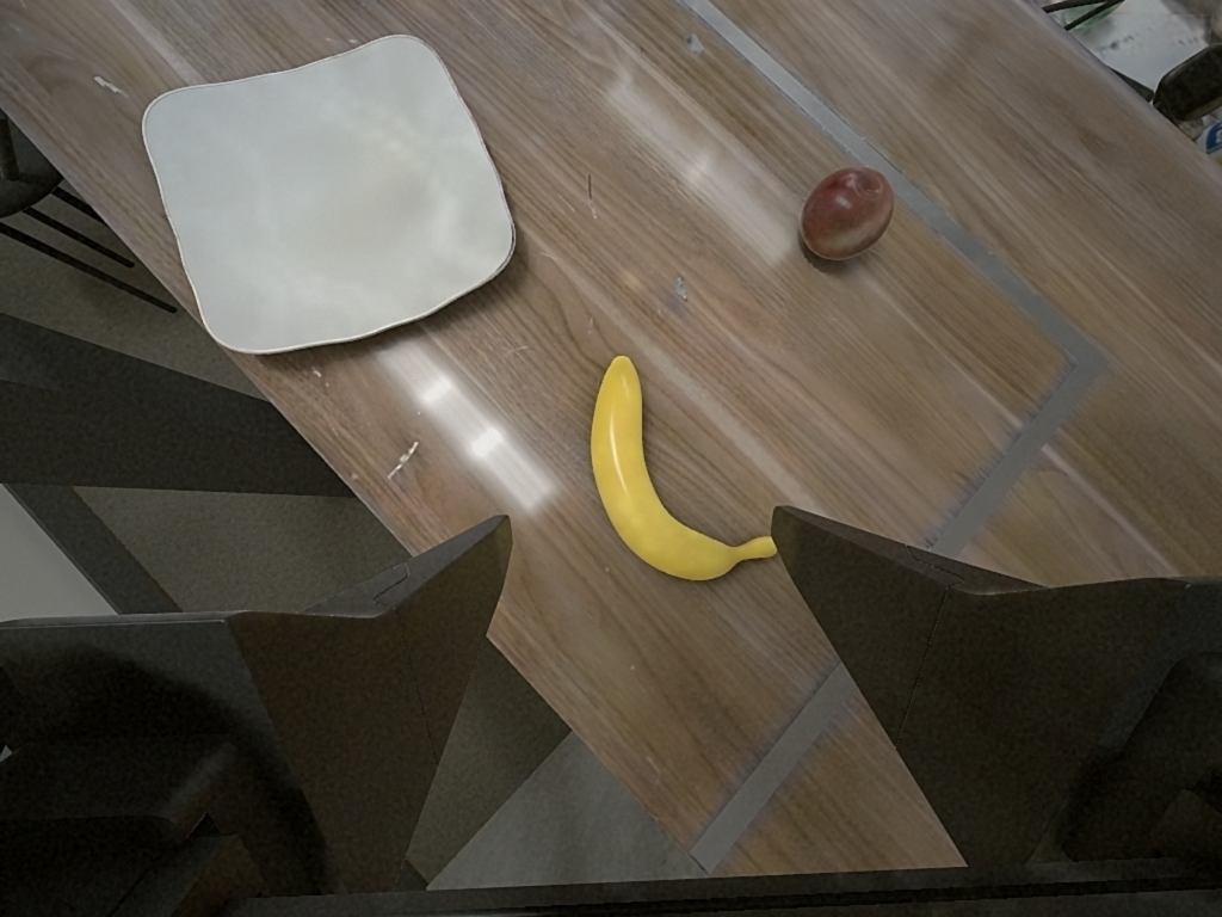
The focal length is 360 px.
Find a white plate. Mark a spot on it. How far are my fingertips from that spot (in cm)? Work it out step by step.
Where the fingertips would meet: at (643, 529), depth ~ 11.1 cm
White plate: at (341, 238), depth ~ 26.1 cm
Forward = object depth - fingertip depth = 26.1 - 11.1 = 15.0 cm
Right of the fingertips ~ -20.2 cm
Down from the fingertips ~ -17.8 cm
Total distance = sqrt(forward**2 + right**2 + down**2) = sqrt(15.0**2 + (-20.2)**2 + (-17.8)**2) = 30.8 cm
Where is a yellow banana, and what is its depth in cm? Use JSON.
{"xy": [661, 545], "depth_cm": 22.1}
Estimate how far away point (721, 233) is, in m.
0.289
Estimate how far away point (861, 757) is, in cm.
24.4
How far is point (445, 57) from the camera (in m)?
0.292
